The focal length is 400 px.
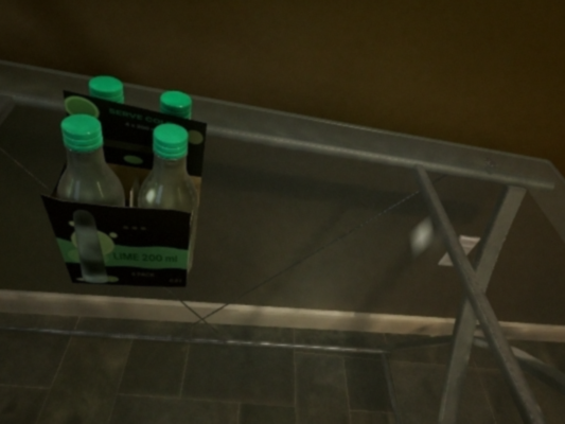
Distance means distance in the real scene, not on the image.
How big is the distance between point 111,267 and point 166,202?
9.5 centimetres

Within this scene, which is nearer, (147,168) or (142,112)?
(142,112)

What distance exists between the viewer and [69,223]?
328 mm

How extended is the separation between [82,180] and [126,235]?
0.058 m

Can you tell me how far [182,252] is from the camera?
0.365 m

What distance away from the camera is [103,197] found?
0.321 meters

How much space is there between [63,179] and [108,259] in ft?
0.272

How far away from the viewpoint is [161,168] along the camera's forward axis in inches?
12.44

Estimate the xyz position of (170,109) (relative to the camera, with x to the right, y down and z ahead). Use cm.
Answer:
(-9.3, -8.4, 33.5)

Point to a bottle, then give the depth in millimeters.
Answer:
(170, 145), 300 millimeters

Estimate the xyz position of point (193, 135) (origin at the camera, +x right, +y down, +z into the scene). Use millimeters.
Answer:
(-74, -64, 337)

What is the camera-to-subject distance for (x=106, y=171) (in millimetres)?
321

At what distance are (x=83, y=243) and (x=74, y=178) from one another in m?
0.063

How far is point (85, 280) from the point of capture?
381 millimetres

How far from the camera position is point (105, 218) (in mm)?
327

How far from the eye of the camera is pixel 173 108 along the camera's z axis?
1.096 feet

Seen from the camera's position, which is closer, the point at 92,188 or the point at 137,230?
the point at 92,188

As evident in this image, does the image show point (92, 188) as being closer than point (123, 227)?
Yes
